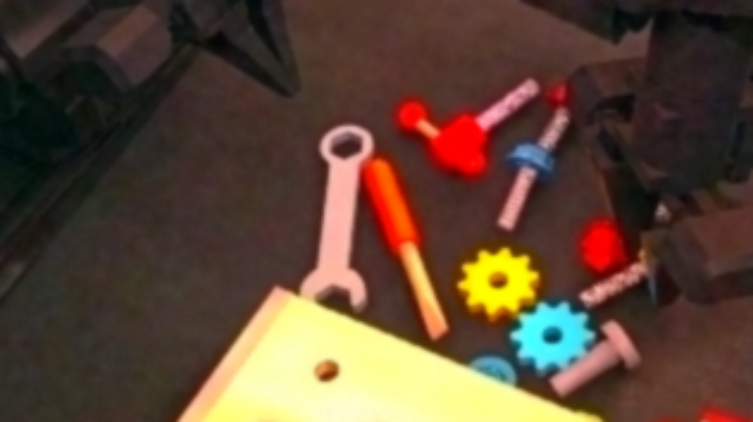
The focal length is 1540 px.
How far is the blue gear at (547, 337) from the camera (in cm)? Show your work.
True size ≈ 4.8 cm
Edge pixels: (519, 348), (588, 323)
Apparent size = √((588 - 519)² + (348 - 323)²) = 73 px
Distance = focal length · true size / apparent size = 1540 · 4.8 / 73 = 101.3 cm
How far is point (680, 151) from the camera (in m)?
0.835
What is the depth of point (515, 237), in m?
1.059
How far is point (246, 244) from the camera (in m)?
1.074
